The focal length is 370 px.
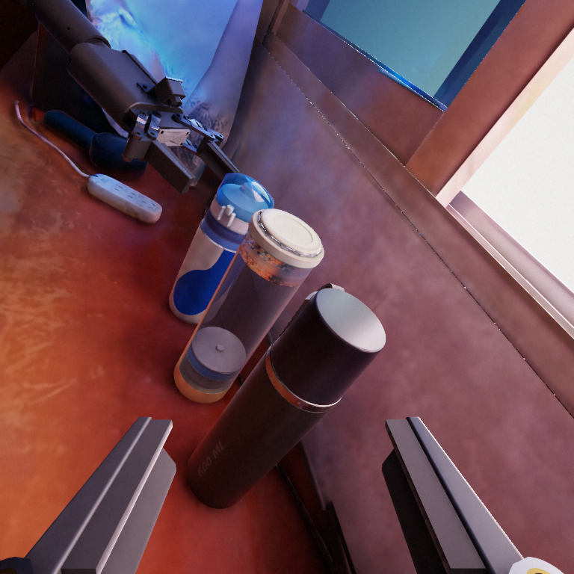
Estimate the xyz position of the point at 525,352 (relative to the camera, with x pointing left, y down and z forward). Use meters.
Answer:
(-0.170, 0.046, 0.260)

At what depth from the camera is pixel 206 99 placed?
0.735 m

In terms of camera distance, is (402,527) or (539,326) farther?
(539,326)

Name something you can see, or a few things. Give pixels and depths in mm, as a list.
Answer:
- white power strip [102,188]: 584 mm
- black cable [304,513]: 376 mm
- black flask [273,418]: 260 mm
- clear bottle [208,377]: 388 mm
- dark blue appliance [108,151]: 637 mm

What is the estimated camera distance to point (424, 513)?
9.3cm

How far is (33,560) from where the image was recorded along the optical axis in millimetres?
79

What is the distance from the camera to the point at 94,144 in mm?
640

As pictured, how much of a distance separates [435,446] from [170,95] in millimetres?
435

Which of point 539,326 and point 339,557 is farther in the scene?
point 339,557

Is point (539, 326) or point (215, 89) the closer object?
point (539, 326)

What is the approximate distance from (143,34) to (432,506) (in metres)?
0.823

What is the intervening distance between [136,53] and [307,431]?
0.735 meters

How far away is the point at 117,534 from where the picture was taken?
88 mm

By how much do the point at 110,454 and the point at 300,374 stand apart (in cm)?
14.2

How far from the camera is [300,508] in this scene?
1.244ft

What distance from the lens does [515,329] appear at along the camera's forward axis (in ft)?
0.882

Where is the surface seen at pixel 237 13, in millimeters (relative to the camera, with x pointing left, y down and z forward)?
(93, -511, 683)

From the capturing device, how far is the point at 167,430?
0.126 metres
